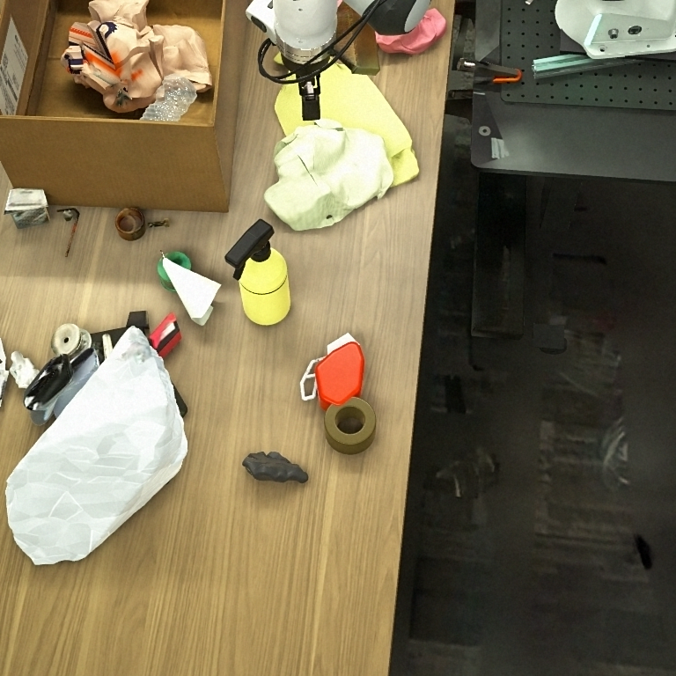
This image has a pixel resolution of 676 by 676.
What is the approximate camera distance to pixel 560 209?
2.842m

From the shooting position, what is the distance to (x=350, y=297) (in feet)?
7.239

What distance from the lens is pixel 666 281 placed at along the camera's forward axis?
2977 mm

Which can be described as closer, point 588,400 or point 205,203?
point 205,203

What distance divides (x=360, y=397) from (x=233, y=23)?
66.4 cm

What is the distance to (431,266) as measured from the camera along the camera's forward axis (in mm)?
2998

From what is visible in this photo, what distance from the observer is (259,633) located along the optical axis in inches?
78.01

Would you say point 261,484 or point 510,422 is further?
point 510,422

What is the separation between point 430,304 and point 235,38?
0.890m

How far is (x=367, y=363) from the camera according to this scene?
2.157m

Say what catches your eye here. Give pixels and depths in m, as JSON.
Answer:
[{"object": "plastic bag", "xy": [91, 448], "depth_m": 1.912}, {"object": "pale green cloth", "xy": [321, 160], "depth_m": 2.224}, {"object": "clear plastic water bottle", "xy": [169, 104], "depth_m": 2.291}, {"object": "peach cloth", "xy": [122, 30], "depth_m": 2.257}, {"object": "red tape dispenser", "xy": [335, 393], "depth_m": 2.082}, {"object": "yellow spray bottle", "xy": [255, 267], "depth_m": 2.041}]

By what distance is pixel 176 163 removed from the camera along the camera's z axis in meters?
2.136

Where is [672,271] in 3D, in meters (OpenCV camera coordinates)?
(0.739, -0.147, 2.986)

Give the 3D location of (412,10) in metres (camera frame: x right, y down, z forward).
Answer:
(0.099, -0.436, 1.795)

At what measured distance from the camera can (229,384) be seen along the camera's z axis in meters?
2.145

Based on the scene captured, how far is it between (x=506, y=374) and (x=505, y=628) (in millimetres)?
543

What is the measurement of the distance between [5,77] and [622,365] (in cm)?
144.2
